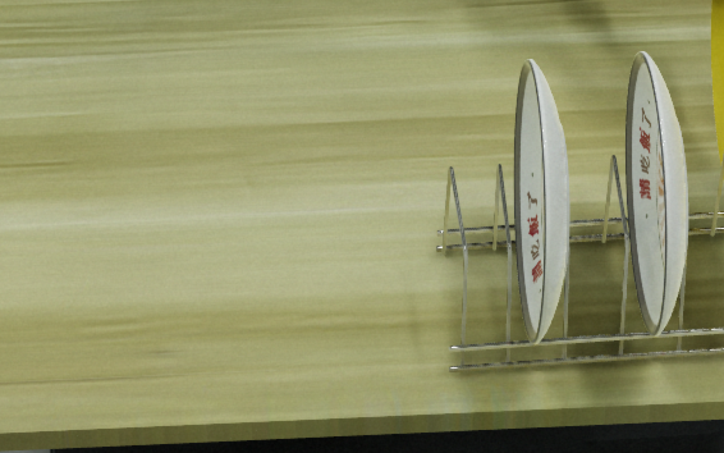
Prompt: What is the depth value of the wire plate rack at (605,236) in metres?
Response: 1.79 metres

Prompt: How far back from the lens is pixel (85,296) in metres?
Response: 1.77 metres

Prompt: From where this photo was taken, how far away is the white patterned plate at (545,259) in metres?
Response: 1.61 metres

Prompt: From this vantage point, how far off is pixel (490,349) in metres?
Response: 1.74 metres

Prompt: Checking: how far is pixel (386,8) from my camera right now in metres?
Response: 1.97 metres

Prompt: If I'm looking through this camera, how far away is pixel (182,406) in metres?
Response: 1.71 metres

